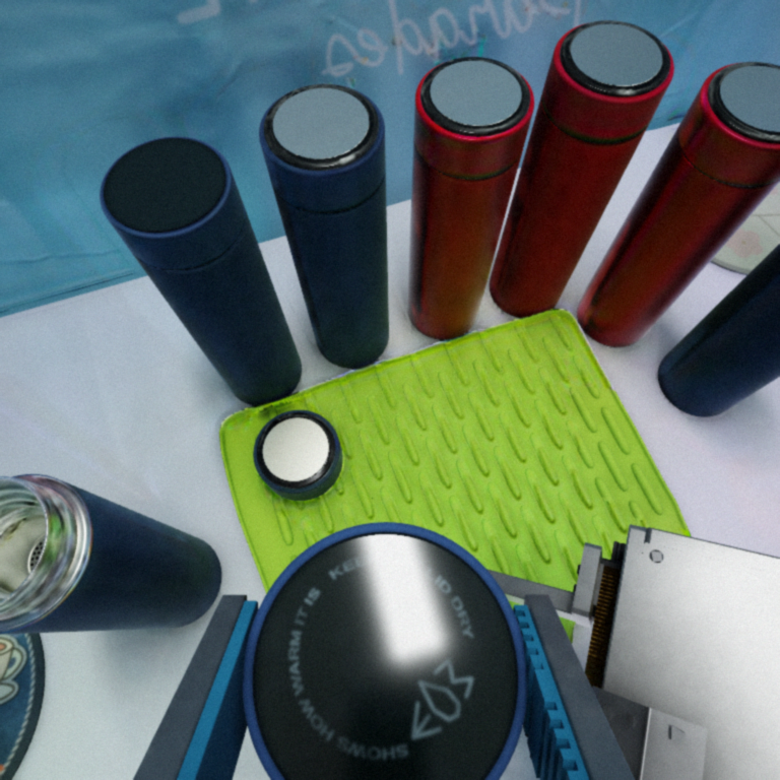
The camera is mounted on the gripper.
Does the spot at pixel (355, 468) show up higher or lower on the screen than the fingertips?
Higher
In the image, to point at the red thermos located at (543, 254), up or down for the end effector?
Up
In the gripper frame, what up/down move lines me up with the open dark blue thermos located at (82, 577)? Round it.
Down: 0.04 m
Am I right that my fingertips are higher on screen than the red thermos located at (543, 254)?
No
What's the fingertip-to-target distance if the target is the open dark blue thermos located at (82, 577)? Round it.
0.15 m
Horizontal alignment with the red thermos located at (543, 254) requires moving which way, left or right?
Right
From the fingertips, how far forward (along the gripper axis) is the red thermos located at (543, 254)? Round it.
0.30 m
